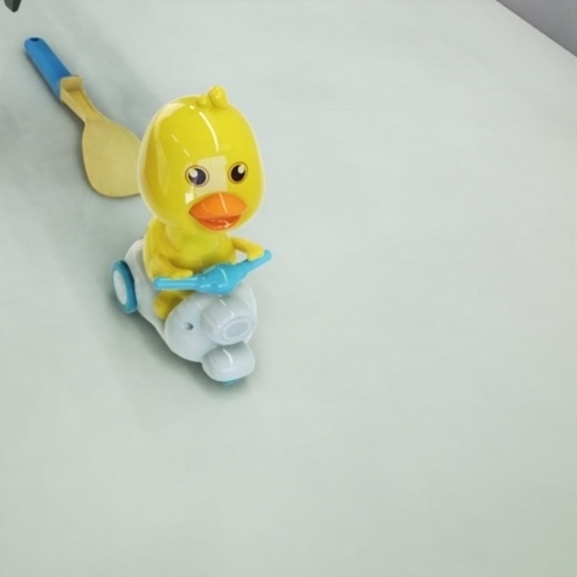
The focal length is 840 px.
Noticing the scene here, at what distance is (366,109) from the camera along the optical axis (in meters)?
0.582

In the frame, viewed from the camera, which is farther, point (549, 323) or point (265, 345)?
point (549, 323)

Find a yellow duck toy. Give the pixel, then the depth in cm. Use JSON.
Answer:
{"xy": [212, 198], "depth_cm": 32.7}

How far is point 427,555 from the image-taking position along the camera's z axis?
0.331 m

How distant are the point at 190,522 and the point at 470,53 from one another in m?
0.478

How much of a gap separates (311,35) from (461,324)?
315 millimetres

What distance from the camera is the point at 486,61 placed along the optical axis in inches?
26.14

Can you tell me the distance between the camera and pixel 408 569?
1.068 ft

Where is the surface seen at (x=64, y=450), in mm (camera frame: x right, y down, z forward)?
(-91, 66, 342)

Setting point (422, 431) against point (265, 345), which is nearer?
point (422, 431)

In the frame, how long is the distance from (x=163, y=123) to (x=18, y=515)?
0.522 ft

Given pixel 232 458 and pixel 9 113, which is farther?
pixel 9 113

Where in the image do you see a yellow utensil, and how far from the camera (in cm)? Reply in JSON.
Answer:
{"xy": [105, 145], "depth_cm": 47.9}

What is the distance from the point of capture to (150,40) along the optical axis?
23.95 inches

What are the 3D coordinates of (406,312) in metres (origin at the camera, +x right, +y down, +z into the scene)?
(0.061, 0.012, 0.434)

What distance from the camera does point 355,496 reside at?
1.138ft

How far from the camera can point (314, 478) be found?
0.350 meters

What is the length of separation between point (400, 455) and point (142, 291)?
0.448 feet

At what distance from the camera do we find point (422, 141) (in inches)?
22.07
